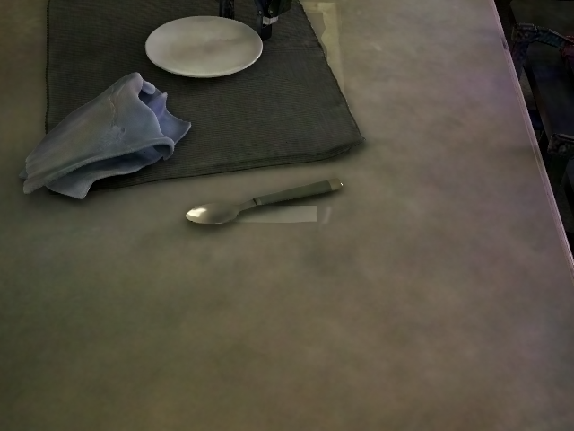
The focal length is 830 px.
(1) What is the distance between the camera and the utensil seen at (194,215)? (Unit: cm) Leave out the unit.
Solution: 78.5
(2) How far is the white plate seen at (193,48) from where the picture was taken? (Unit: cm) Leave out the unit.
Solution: 99.8
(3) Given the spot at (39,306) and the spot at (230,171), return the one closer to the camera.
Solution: spot at (39,306)
